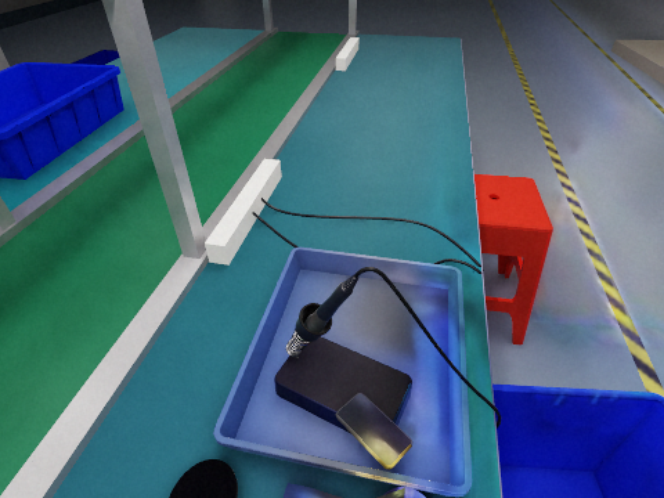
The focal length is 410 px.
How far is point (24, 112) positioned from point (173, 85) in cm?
44.5

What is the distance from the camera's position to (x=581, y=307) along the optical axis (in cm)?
152.5

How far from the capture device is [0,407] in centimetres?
51.1

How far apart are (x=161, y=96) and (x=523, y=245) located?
1.02 m

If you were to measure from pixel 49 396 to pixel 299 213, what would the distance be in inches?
19.20

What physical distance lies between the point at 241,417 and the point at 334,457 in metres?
0.12

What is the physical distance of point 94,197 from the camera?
0.88 m

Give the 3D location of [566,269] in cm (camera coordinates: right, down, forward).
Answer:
(95.6, 8.1, 168.4)

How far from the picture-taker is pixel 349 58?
1551 millimetres

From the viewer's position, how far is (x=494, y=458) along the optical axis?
1.501 feet

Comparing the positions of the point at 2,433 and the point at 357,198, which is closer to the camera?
the point at 2,433

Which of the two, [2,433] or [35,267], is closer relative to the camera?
[2,433]

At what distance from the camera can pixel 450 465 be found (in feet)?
1.47

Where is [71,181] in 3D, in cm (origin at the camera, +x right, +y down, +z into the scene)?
(-56.7, -14.6, 89.4)

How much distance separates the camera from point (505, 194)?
1.27 metres

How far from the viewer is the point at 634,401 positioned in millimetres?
885

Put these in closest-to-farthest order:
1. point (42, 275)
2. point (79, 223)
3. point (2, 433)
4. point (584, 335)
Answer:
point (2, 433) < point (42, 275) < point (79, 223) < point (584, 335)

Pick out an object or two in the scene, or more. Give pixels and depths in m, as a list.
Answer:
- small rounded rectangular slab (358, 415): 0.459 m
- red stool (519, 201): 1.242 m
- blue crate (60, 105): 0.974 m
- soldering iron stand (310, 367): 0.513 m
